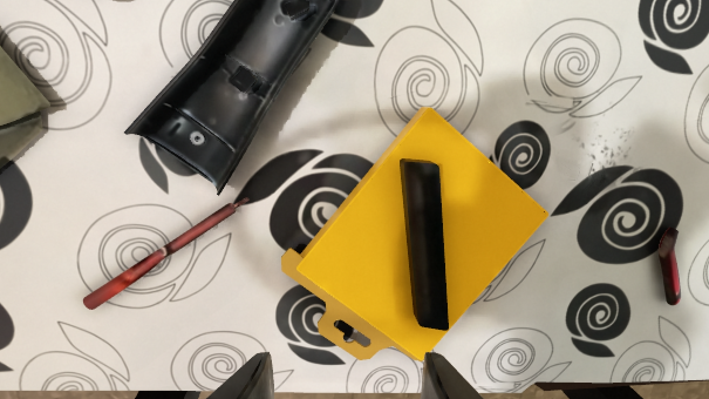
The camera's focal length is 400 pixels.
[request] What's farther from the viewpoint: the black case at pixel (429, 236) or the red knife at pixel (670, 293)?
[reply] the red knife
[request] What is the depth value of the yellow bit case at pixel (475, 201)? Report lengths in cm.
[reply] 23.7 cm
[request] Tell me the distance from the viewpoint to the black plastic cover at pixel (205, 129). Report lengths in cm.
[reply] 21.7 cm
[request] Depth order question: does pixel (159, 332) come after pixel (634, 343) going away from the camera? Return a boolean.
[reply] false
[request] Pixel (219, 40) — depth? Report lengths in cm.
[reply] 20.2 cm
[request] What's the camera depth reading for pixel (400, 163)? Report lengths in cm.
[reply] 22.4 cm
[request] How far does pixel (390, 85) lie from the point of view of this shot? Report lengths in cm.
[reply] 22.9 cm
